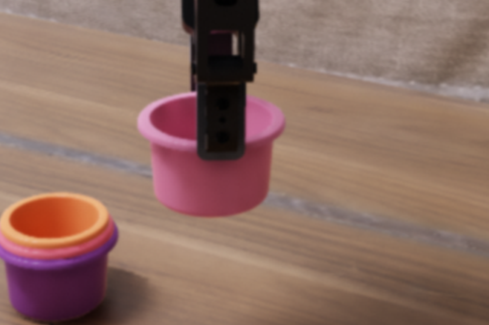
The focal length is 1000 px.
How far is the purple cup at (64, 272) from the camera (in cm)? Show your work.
Physical size ≈ 5.4 cm
Endpoints: (6, 278), (106, 269)
Size in pixels = √((106 - 6)² + (278 - 269)²) = 100 px
Depth = focal length × physical size / size in pixels = 1000 × 5.4 / 100 = 54.0 cm
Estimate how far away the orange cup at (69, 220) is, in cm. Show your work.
Physical size ≈ 5.9 cm
Endpoints: (0, 220), (109, 220)
Size in pixels = 109 - 0 = 109 px
Depth = focal length × physical size / size in pixels = 1000 × 5.9 / 109 = 54.1 cm
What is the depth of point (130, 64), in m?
0.942
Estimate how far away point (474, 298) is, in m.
0.596
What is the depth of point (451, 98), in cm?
90.6
